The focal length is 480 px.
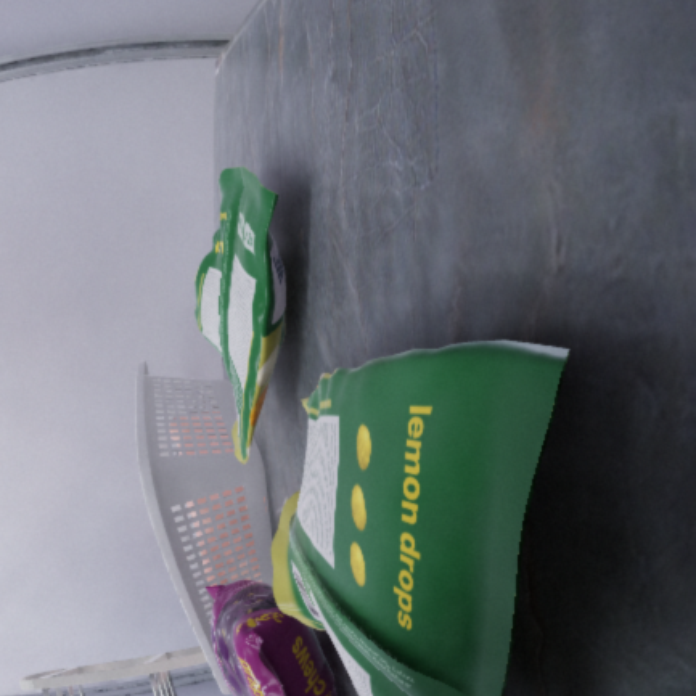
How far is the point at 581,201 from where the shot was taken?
0.073 meters

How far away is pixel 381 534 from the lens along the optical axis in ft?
0.295

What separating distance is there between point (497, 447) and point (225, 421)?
42.1 cm

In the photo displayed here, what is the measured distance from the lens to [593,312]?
0.074 metres

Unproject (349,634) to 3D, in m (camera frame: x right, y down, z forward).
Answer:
(0.000, 0.068, 0.101)

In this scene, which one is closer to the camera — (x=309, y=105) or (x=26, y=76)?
(x=309, y=105)

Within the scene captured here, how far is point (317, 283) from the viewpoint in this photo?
0.691 feet

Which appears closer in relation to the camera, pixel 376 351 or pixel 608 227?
pixel 608 227

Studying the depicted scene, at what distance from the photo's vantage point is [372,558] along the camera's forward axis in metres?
0.093

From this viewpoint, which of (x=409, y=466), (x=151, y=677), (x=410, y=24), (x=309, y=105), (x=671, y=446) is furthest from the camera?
(x=151, y=677)

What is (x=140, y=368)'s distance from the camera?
0.500m

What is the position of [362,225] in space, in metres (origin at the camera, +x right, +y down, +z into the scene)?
(0.005, -0.041, 0.159)

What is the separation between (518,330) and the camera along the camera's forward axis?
0.093 metres

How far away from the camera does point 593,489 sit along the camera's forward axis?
0.249 ft

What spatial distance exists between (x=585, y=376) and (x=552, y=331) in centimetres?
1.1

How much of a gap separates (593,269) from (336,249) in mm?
123

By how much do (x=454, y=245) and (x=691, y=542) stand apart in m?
0.082
